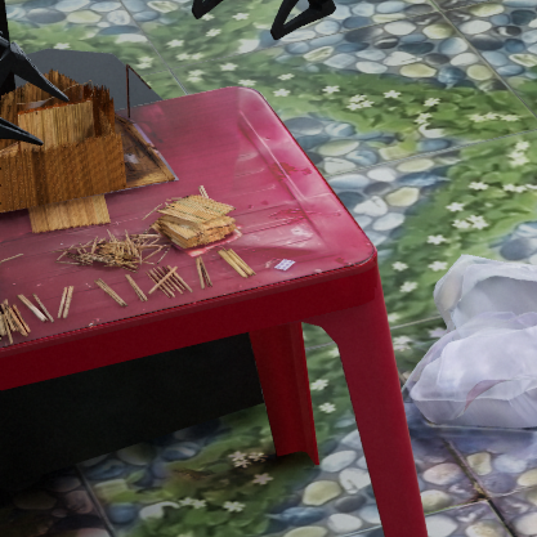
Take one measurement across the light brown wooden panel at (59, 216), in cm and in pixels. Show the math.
True span ≈ 7.7 cm
Opposite edges: (31, 221), (106, 208)
Apparent span = √((106 − 31)² + (221 − 208)²) = 76 px
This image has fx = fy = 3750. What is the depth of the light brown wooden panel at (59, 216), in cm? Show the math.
Distance from the camera = focal length × true span ÷ apparent span = 3750 × 7.7 ÷ 76 = 379.9 cm
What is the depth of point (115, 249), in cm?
369.0
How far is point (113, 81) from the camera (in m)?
4.605
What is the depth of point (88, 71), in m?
4.634
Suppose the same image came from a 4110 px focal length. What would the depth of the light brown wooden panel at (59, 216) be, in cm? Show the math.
Distance from the camera = focal length × true span ÷ apparent span = 4110 × 7.7 ÷ 76 = 416.4 cm
